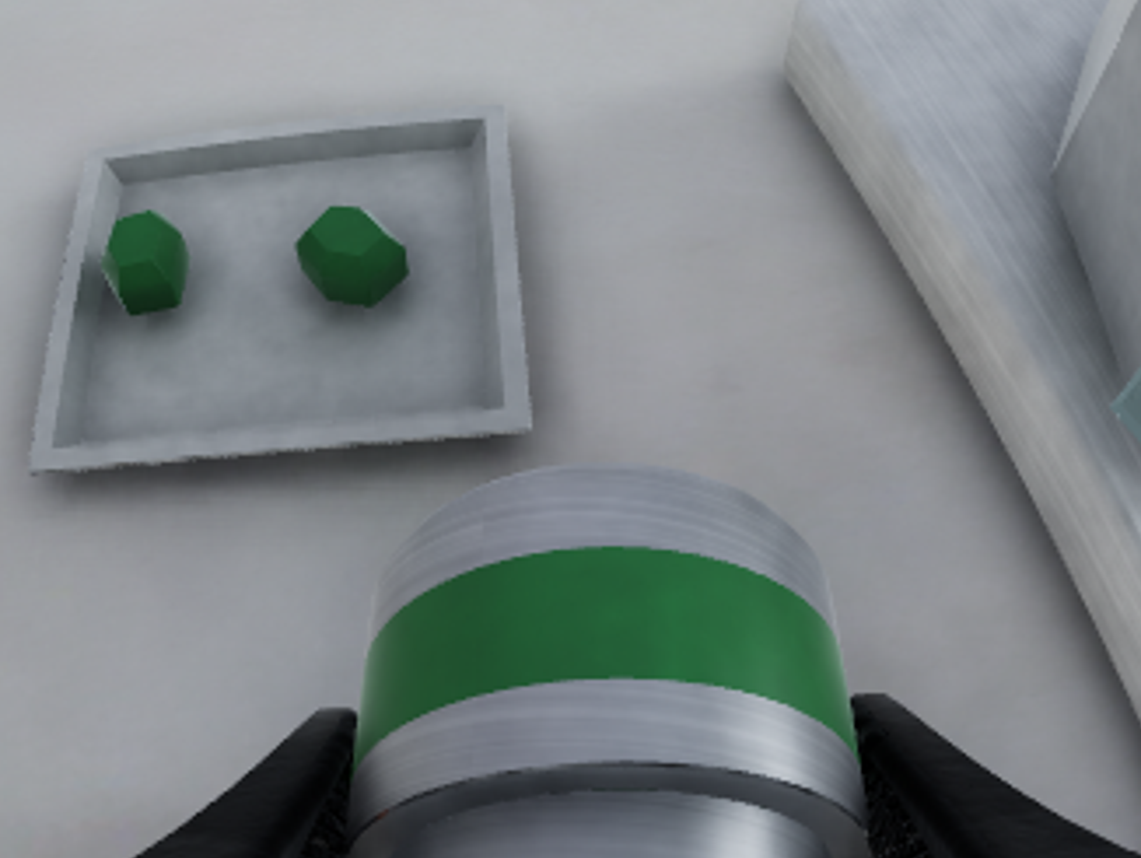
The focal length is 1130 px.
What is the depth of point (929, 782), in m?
0.096
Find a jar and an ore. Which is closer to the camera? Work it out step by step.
Jar: at (558, 684), depth ~ 9.2 cm
Ore: at (362, 243), depth ~ 18.1 cm
Depths: 9.2 < 18.1
Closer: jar
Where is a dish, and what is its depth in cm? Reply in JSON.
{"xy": [257, 358], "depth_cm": 18.6}
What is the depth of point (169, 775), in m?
0.159
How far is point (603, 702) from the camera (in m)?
0.091
